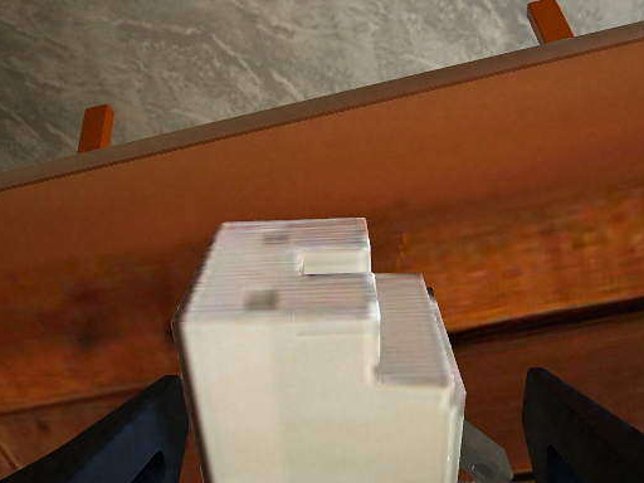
What's the distance to point (297, 264) from the camera position? Answer in a sentence. Relative to the camera, point (297, 264) sits at a depth of 102 mm.
Can you measure the white breaker at pixel (277, 380) to point (297, 264)? Reply in plain English. Straight-line distance, the white breaker at pixel (277, 380) to point (297, 264): 21 mm.
52 mm: is the white breaker at pixel (277, 380) farther than that from the camera? yes
Compute the norm of the vector from point (269, 333) to point (370, 286). Answer in a sentence. distance from point (269, 333) to point (370, 286) is roughly 18 mm
How far does point (372, 315) lie from the point of view of this shot? Answer in a sentence. Along the camera's viewing axis, point (372, 315) is 88 mm out.
Estimate the distance between the camera and point (306, 408). Answer in a sentence. The depth of point (306, 408) is 97 mm.
Report the depth value at point (370, 286). Answer in a sentence. The camera is separated from point (370, 286) by 95 mm.
Can you tell how far point (269, 333) is from the camera? Answer in a sentence. Along the camera's viewing axis, point (269, 333) is 90 mm out.
